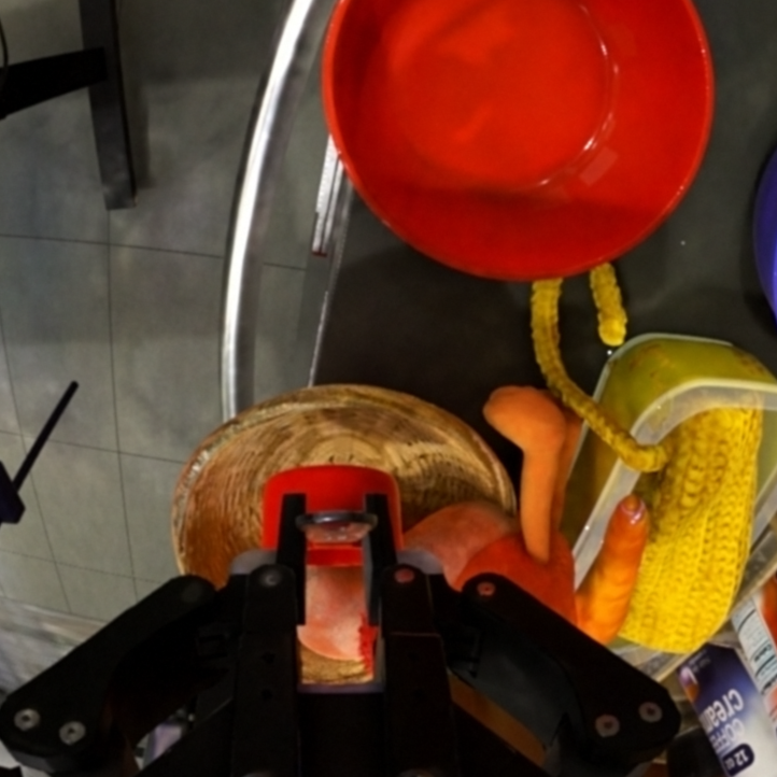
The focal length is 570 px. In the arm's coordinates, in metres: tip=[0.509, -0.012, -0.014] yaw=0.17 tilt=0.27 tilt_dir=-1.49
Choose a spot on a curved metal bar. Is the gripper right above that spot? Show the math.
Curved metal bar: pixel (243, 270)
Where the gripper would land: (336, 401)
Offset right in the picture ~ -0.056 m
Offset up in the picture ~ -0.003 m
Picture right, in the arm's axes = (cos(yaw), sin(yaw)) = (cos(0.17), sin(0.17)) = (0.986, 0.169)
Picture up, in the arm's axes = (-sin(yaw), cos(yaw)) = (-0.169, 0.986)
Move = offset right * picture right + offset up * picture up = -0.056 * (0.986, 0.169) + (-0.003) * (-0.169, 0.986) = (-0.055, -0.012) m
Goal = tip + move = (0.509, -0.012) + (-0.055, -0.012) = (0.454, -0.024) m
Distance to move = sqrt((-0.055)**2 + (-0.012)**2) = 0.056 m
Lined up (within 0.02 m)? 0.056 >= 0.02, so no
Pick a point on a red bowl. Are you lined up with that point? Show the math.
Red bowl: pixel (546, 27)
Where the gripper would land: (336, 401)
Offset right in the picture ~ 0.081 m
Offset up in the picture ~ 0.144 m
Picture right, in the arm's axes = (cos(yaw), sin(yaw)) = (cos(0.17), sin(0.17)) = (0.986, 0.169)
Picture up, in the arm's axes = (-sin(yaw), cos(yaw)) = (-0.169, 0.986)
Move = offset right * picture right + offset up * picture up = 0.081 * (0.986, 0.169) + 0.144 * (-0.169, 0.986) = (0.056, 0.156) m
Goal = tip + move = (0.509, -0.012) + (0.056, 0.156) = (0.565, 0.144) m
Distance to move = sqrt(0.056**2 + 0.156**2) = 0.166 m
Lined up (within 0.02 m)? 0.166 >= 0.02, so no
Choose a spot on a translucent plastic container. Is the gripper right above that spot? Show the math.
Translucent plastic container: pixel (691, 382)
Where the gripper would land: (336, 401)
Offset right in the picture ~ 0.152 m
Offset up in the picture ~ 0.016 m
Picture right, in the arm's axes = (cos(yaw), sin(yaw)) = (cos(0.17), sin(0.17)) = (0.986, 0.169)
Picture up, in the arm's axes = (-sin(yaw), cos(yaw)) = (-0.169, 0.986)
Move = offset right * picture right + offset up * picture up = 0.152 * (0.986, 0.169) + 0.016 * (-0.169, 0.986) = (0.147, 0.041) m
Goal = tip + move = (0.509, -0.012) + (0.147, 0.041) = (0.656, 0.029) m
Distance to move = sqrt(0.147**2 + 0.041**2) = 0.153 m
Lined up (within 0.02 m)? 0.153 >= 0.02, so no
